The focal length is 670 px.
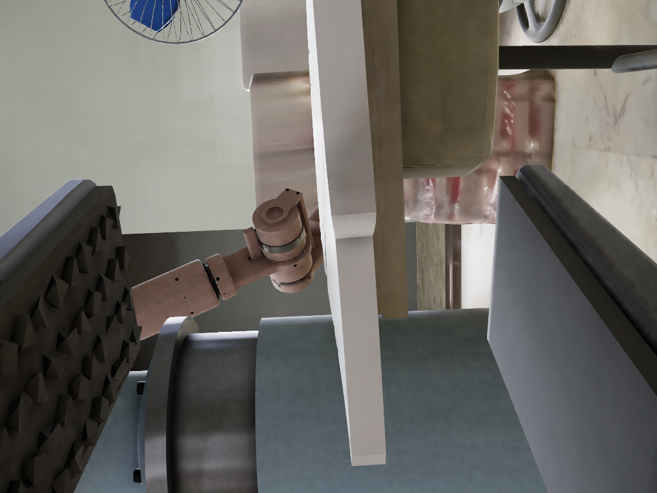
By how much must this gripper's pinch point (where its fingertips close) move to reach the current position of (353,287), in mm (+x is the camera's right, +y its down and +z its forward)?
(8, 6, 46)

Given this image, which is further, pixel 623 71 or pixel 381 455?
pixel 623 71

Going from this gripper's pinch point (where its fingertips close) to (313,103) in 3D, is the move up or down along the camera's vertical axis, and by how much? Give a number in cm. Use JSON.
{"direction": "up", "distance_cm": 15.0}

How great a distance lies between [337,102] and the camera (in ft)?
0.351

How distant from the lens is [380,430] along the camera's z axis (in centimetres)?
14.4

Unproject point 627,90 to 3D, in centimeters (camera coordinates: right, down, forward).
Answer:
(71.8, -37.5, 162.0)

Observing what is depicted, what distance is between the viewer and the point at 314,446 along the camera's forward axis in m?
0.452

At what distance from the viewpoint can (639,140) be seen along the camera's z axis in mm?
1570

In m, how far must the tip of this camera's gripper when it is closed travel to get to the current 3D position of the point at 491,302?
0.025

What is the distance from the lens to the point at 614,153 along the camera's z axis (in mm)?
1699

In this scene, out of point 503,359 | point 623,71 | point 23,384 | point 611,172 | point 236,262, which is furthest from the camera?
point 611,172

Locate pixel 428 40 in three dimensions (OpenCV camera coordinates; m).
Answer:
(0.036, -0.074, 0.242)

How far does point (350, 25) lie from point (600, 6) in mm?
1877

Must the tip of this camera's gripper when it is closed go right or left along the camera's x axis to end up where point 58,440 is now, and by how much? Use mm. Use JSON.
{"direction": "left", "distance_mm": 24}

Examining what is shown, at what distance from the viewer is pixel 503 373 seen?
0.086 meters

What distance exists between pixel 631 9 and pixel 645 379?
177.5 cm

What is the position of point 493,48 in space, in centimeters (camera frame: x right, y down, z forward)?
(6.0, -7.2, 24.4)

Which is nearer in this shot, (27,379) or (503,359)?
(27,379)

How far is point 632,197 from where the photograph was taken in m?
1.617

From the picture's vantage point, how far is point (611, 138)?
5.624 feet

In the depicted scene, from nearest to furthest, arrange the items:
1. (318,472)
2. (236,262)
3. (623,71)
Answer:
(318,472) → (623,71) → (236,262)

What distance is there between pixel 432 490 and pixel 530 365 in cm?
41.5

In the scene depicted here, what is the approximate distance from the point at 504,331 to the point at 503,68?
2.339 feet

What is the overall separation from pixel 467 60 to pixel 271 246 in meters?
0.707

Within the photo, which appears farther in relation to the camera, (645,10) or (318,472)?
(645,10)

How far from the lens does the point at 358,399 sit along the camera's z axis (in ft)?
0.468

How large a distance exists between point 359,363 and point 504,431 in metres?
0.348
